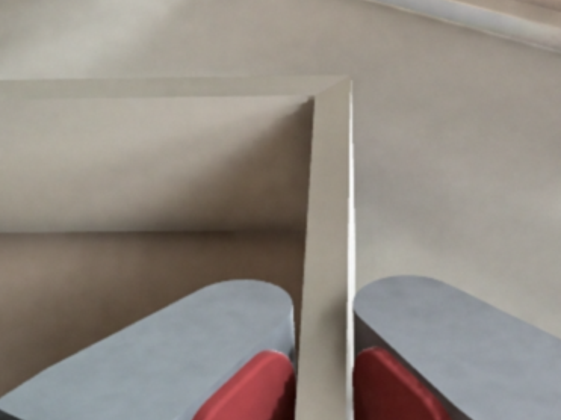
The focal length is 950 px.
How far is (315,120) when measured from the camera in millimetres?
210

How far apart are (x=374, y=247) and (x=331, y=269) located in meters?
0.09

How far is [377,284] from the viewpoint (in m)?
0.17

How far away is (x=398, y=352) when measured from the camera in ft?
0.49

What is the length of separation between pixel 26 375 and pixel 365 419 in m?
0.09

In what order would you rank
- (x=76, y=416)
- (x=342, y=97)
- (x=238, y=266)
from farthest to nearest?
(x=238, y=266), (x=342, y=97), (x=76, y=416)

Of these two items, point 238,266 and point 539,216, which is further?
point 539,216

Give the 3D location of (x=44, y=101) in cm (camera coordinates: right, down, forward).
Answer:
(-5.4, -2.5, 22.4)

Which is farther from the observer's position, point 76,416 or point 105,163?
point 105,163

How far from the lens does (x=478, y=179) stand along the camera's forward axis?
10.97 inches

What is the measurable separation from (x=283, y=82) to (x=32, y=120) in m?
0.06

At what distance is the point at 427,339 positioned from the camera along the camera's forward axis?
151 mm

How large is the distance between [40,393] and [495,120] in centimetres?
19.5

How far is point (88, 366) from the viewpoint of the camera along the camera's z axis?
15.0 centimetres

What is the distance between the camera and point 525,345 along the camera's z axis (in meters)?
0.15

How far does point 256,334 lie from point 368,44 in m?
0.20

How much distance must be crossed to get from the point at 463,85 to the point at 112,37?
0.13m

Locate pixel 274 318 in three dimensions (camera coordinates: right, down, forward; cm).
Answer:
(-0.1, 1.8, 16.0)

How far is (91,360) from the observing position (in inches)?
5.96

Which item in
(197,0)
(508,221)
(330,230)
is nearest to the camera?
(330,230)

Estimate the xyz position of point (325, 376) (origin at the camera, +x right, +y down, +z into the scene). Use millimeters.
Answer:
(8, 28, 157)

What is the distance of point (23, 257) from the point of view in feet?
0.80

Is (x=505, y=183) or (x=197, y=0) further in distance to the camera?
(x=197, y=0)
